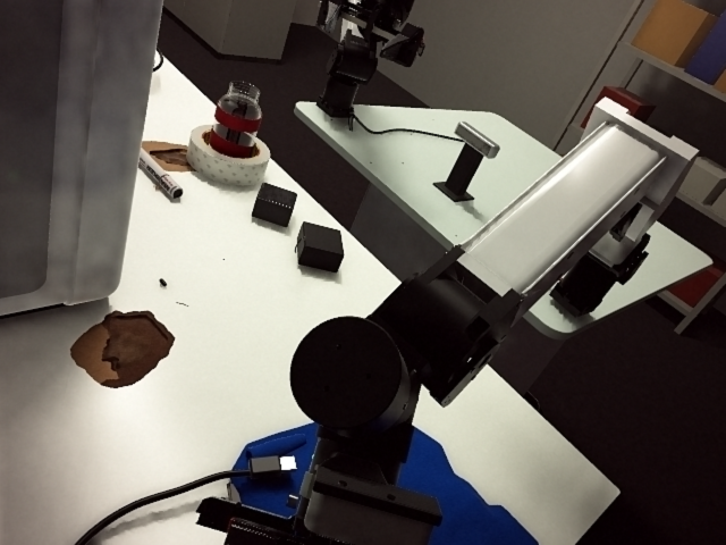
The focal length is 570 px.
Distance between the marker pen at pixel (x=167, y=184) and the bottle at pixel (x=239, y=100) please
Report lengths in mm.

150 mm or so.

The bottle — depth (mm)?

Estimated at 766 mm.

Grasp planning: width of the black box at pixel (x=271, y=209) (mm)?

About 49 mm, judging by the image.

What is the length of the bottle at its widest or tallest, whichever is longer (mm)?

I'd guess 105 mm.

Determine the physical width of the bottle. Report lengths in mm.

Probably around 62 mm.

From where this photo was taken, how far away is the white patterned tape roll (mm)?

Its depth is about 785 mm.

